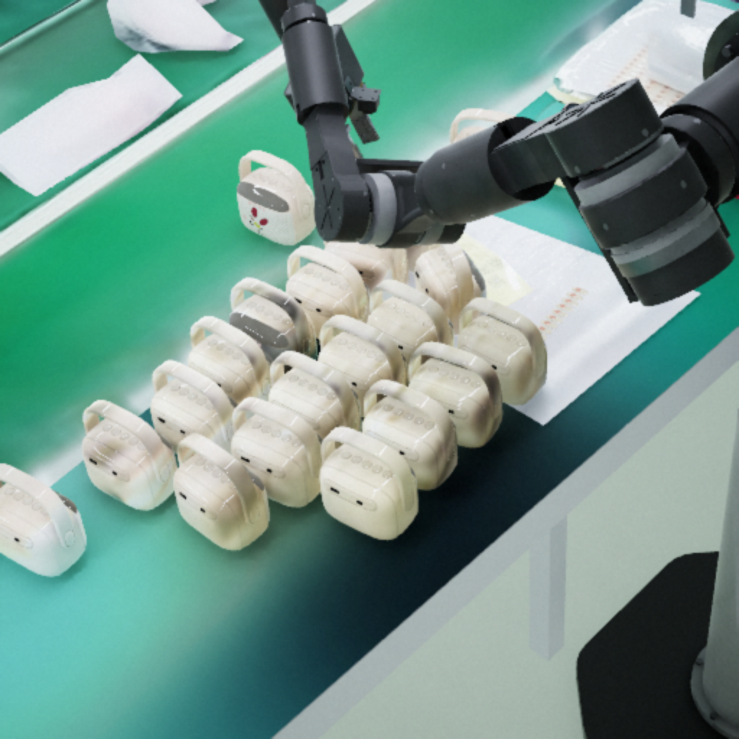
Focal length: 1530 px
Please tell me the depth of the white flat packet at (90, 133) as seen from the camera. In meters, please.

Roughly 2.31 m

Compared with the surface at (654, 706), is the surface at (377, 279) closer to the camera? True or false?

True

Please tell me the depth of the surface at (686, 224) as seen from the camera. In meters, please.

Roughly 1.31 m

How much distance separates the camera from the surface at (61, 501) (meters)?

Roughly 1.64 m

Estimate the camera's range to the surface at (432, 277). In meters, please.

Roughly 1.91 m

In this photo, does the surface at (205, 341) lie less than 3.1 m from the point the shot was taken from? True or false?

True

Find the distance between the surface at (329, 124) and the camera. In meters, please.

Roughly 1.67 m

